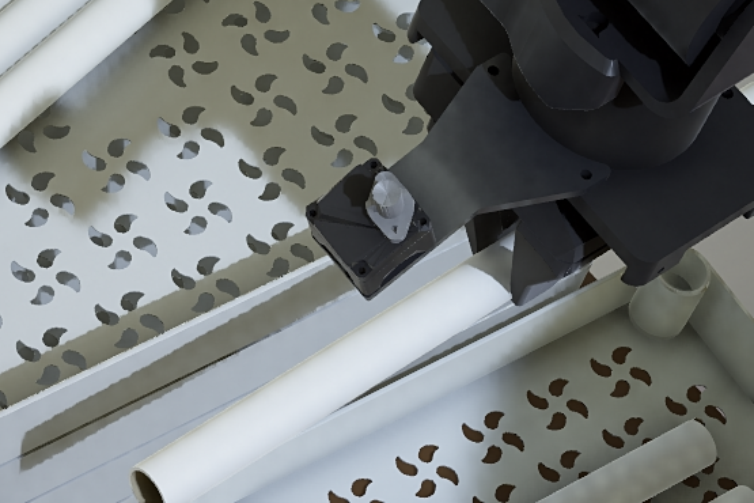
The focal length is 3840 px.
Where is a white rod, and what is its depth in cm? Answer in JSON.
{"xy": [385, 347], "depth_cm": 112.1}
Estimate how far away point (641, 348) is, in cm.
137.1
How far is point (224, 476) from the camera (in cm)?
109.4
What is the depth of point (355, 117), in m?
1.308
